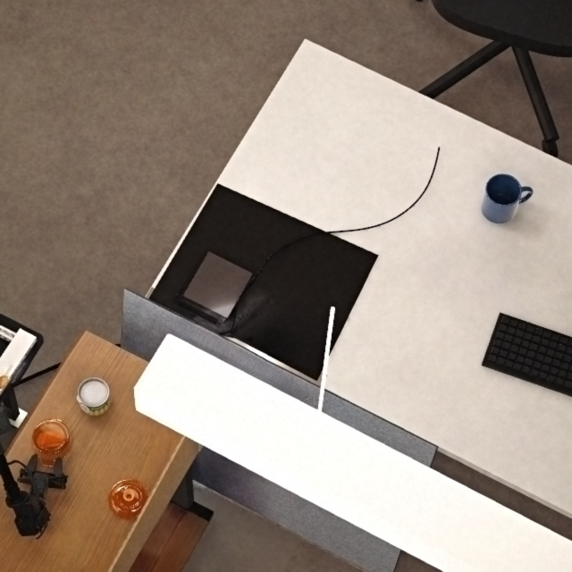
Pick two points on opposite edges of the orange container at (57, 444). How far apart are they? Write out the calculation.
Actual size ~ 8.6 cm
Edge pixels: (34, 451), (69, 430)
Apparent size = sqrt((69 - 34)**2 + (451 - 430)**2) = 41 px
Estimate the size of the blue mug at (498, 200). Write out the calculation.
Actual size ~ 11.6 cm
Edge pixels: (485, 217), (517, 179)
Apparent size = sqrt((517 - 485)**2 + (217 - 179)**2) = 50 px
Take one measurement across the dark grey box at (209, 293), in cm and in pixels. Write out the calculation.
Actual size ~ 14.3 cm
Edge pixels: (195, 315), (230, 261)
Apparent size = sqrt((230 - 195)**2 + (315 - 261)**2) = 64 px
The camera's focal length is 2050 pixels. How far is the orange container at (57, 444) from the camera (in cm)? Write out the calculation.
Distance = focal length * actual size / apparent size = 2050 * 8.6 / 41 = 430.0 cm
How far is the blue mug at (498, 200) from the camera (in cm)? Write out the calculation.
Distance = focal length * actual size / apparent size = 2050 * 11.6 / 50 = 475.6 cm
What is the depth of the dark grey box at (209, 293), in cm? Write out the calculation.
Distance = focal length * actual size / apparent size = 2050 * 14.3 / 64 = 458.0 cm
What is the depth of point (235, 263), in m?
4.511
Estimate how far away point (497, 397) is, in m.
4.403
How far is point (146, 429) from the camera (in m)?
4.362
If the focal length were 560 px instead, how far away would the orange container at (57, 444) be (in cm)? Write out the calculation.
Distance = focal length * actual size / apparent size = 560 * 8.6 / 41 = 117.5 cm
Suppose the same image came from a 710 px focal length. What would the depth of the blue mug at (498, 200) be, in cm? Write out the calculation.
Distance = focal length * actual size / apparent size = 710 * 11.6 / 50 = 164.7 cm
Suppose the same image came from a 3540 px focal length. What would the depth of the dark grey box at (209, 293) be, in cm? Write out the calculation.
Distance = focal length * actual size / apparent size = 3540 * 14.3 / 64 = 791.0 cm
